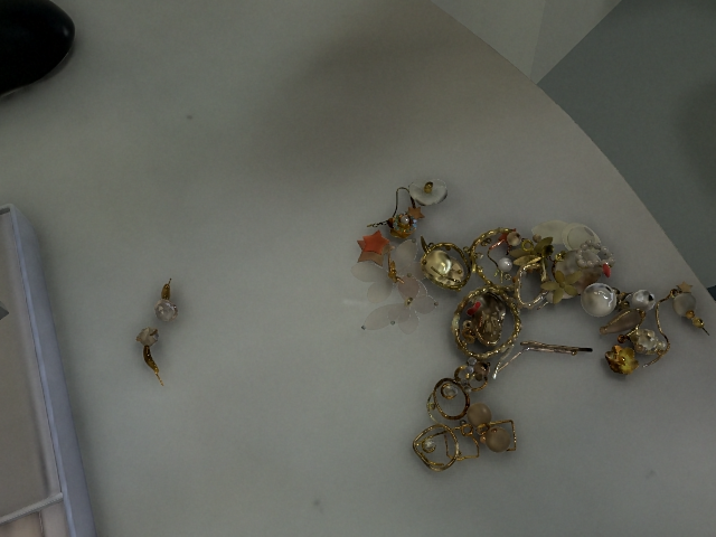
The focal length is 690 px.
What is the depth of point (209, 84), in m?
0.42
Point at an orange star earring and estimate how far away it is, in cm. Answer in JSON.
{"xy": [371, 243], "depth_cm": 35.2}
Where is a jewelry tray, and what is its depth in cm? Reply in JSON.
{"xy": [67, 505], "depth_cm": 28.2}
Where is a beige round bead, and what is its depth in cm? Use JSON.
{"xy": [498, 437], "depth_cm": 29.6}
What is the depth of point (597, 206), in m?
0.36
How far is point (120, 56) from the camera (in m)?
0.43
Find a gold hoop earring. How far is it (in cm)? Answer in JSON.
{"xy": [431, 442], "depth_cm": 30.0}
